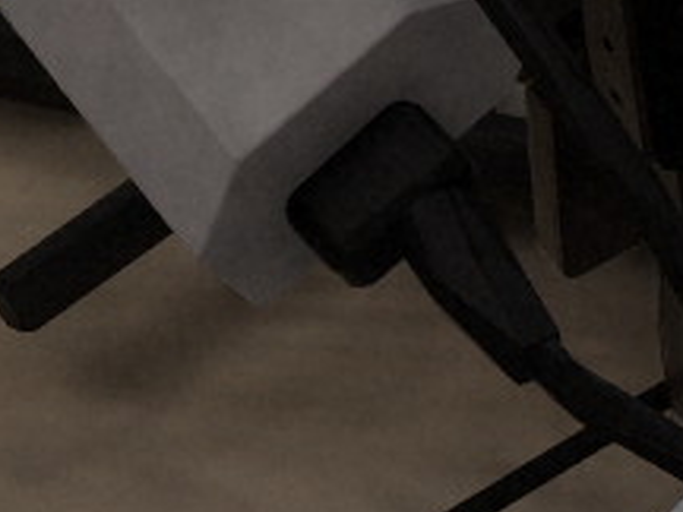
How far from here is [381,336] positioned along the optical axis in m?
1.003

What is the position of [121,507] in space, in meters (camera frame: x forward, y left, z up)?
(0.987, 0.029, -0.033)

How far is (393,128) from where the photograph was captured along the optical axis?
761 millimetres

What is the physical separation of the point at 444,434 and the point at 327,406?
1.6cm

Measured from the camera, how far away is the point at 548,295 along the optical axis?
1006 millimetres

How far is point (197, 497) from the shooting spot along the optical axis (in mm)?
988

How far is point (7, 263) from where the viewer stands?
1014mm

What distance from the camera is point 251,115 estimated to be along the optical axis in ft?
2.479

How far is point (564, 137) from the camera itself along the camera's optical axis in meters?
0.944

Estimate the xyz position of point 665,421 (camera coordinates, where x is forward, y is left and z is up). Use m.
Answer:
(0.742, -0.032, -0.016)

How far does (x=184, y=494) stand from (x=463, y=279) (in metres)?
0.239

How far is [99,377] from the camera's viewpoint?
1.001 m

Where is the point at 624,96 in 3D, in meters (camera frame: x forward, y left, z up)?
(0.888, -0.033, 0.019)

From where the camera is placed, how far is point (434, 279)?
75.5 cm
